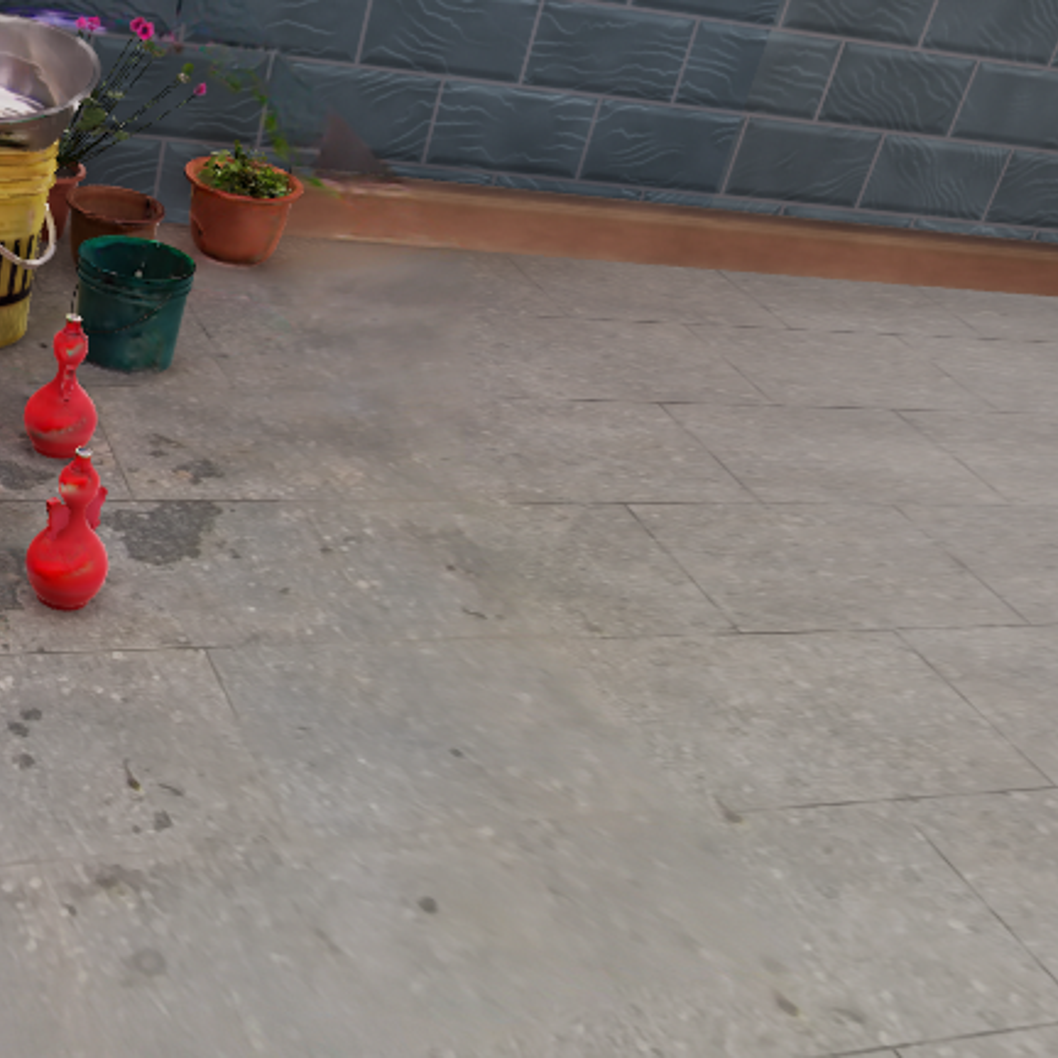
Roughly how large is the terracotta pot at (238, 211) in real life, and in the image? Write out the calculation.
Real size ≈ 25.0 cm
Edges: (206, 257), (258, 151)
Apparent size = √((258 - 206)² + (257 - 151)²) = 118 px
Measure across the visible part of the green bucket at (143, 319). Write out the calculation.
Real size ≈ 19.0 cm
Edges: (78, 300), (183, 311)
Apparent size = √((183 - 78)² + (311 - 300)²) = 106 px
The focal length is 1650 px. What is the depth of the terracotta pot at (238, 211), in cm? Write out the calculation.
Distance = focal length × real size / apparent size = 1650 × 25.0 / 118 = 349.6 cm
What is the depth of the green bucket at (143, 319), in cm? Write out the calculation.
Distance = focal length × real size / apparent size = 1650 × 19.0 / 106 = 295.8 cm
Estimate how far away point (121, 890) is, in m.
1.879
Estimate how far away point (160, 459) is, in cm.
277.5
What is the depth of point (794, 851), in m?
2.182
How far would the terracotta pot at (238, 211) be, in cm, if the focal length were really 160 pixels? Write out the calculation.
Distance = focal length × real size / apparent size = 160 × 25.0 / 118 = 33.9 cm
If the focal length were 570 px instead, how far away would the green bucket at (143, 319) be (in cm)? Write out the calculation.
Distance = focal length × real size / apparent size = 570 × 19.0 / 106 = 102.2 cm
